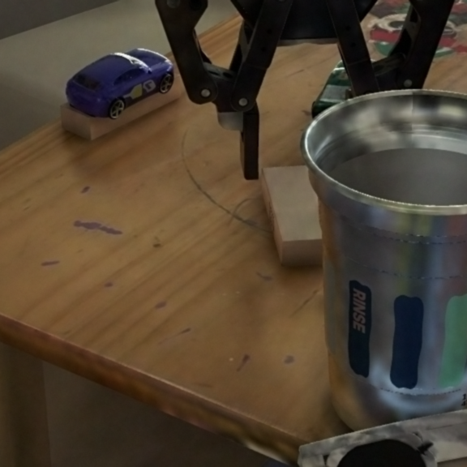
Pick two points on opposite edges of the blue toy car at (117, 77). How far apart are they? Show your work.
True span ≈ 3.3 cm
Opposite edges: (106, 56), (131, 105)
Span in pixels = √((131 - 106)² + (105 - 56)²) = 55 px
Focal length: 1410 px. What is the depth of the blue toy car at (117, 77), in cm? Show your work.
Depth = focal length · true span / span in pixels = 1410 · 3.3 / 55 = 84.6 cm
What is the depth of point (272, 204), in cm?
71.2
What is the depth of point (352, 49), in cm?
64.9
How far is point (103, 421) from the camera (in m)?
2.057
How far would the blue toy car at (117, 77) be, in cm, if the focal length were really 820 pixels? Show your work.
Depth = focal length · true span / span in pixels = 820 · 3.3 / 55 = 49.2 cm
